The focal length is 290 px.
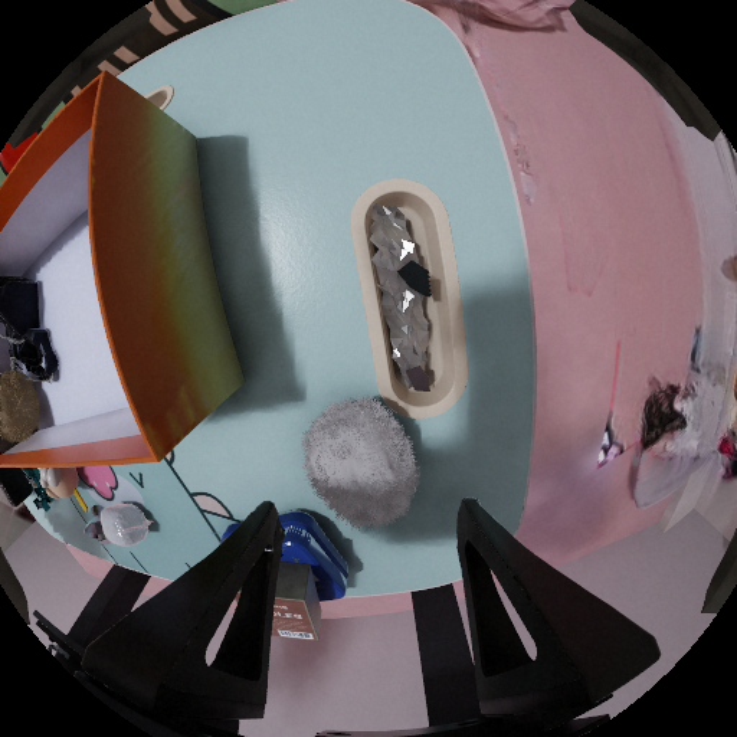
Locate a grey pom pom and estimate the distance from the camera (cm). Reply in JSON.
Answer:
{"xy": [379, 490], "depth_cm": 9.9}

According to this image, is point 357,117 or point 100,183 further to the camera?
point 357,117

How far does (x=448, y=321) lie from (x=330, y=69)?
0.136m

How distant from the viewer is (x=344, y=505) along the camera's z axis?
0.101 metres

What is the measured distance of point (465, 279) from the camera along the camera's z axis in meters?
0.116

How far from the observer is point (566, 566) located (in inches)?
19.37

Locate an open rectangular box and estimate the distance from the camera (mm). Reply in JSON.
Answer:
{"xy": [104, 267], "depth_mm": 49}

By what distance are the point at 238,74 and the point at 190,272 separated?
0.368ft

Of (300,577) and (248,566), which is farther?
(300,577)

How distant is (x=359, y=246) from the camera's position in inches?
4.39

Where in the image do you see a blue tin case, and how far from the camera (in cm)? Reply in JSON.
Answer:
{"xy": [290, 521], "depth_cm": 13.6}

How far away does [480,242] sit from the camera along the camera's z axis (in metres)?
0.112

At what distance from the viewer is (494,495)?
5.85 inches

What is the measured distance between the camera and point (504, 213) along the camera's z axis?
0.354 feet

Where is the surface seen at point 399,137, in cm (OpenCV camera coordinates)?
(1.3, -9.9, 9.8)

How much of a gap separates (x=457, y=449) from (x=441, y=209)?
0.112 metres

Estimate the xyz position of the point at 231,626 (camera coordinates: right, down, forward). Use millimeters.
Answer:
(-43, 80, 59)

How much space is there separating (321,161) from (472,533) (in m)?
0.147

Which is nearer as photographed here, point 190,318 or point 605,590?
point 190,318

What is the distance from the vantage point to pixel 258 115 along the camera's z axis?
0.093 meters
